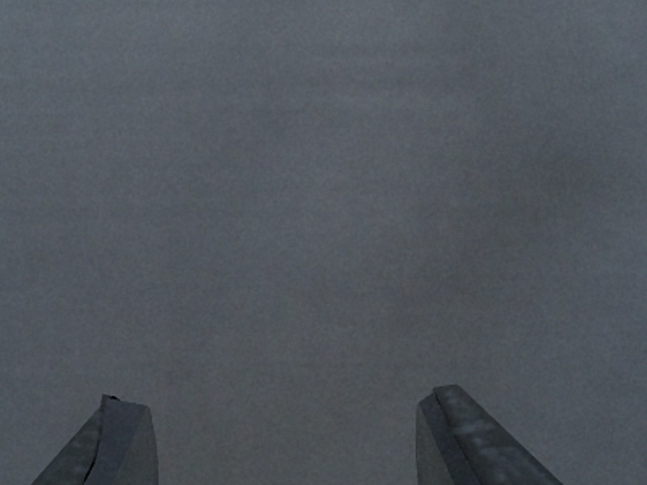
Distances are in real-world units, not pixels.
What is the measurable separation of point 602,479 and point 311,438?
6.7 centimetres

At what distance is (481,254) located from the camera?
31.7cm

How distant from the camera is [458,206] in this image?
0.316 metres

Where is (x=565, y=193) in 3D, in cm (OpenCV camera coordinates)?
(5.4, -1.1, 31.7)

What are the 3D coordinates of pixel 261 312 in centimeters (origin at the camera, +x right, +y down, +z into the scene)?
(-1.4, 1.6, 31.6)

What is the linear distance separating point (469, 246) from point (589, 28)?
5.6 cm

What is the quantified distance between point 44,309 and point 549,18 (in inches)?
5.17

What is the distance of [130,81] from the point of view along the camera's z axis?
0.313 meters

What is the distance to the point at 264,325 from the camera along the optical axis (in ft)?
1.037

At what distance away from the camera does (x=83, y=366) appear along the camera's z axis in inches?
12.41

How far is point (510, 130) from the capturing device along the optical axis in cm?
31.6

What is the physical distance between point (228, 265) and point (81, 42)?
0.198 feet

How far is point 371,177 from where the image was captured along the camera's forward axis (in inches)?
12.43

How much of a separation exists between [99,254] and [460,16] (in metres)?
0.097

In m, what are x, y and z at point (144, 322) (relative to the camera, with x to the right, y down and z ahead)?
(-0.041, 0.018, 0.315)

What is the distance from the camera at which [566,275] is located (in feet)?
1.042

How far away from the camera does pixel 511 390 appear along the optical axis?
318 mm

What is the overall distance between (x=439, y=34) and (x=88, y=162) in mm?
84
